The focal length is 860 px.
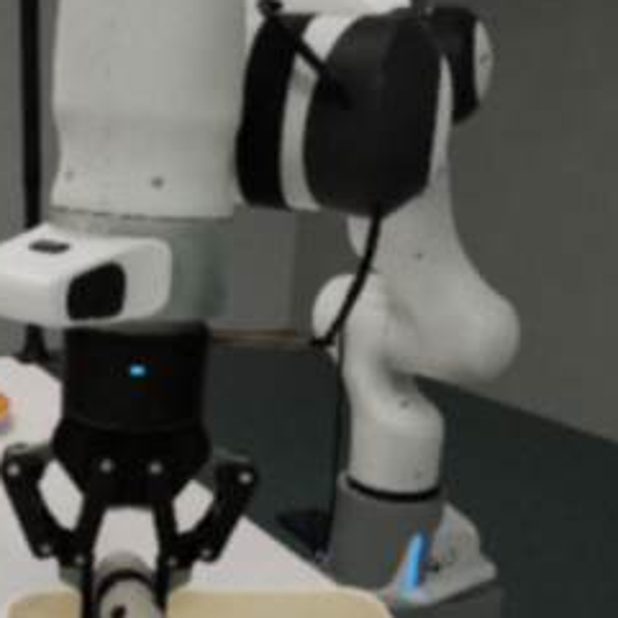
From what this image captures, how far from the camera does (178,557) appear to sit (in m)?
0.44

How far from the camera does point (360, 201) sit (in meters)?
0.46

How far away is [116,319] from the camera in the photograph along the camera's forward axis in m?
0.37

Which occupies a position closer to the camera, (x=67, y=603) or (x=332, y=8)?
(x=67, y=603)

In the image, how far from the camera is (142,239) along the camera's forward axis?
1.241ft

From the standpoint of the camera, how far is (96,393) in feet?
1.31

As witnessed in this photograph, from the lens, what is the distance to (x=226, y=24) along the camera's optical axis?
388 mm

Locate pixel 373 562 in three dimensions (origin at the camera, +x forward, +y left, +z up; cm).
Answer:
(106.5, -8.1, -31.6)

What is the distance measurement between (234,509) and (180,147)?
0.611ft

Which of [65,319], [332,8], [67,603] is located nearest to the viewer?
[65,319]

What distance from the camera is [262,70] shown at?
17.43 inches

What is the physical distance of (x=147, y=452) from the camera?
17.03 inches

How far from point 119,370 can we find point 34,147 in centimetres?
121.3

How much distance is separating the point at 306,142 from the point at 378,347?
626mm

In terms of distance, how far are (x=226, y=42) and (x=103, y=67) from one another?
0.06 m

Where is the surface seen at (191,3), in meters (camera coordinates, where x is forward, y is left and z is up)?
(0.373, 0.050, 0.124)

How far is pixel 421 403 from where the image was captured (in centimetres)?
108.6

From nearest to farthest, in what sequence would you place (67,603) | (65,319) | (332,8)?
(65,319)
(67,603)
(332,8)

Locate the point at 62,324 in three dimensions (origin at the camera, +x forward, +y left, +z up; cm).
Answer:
(34.8, 10.1, -0.6)

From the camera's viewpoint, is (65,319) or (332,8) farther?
(332,8)

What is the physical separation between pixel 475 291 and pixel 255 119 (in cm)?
59.8

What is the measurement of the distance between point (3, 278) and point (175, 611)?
10.82 inches
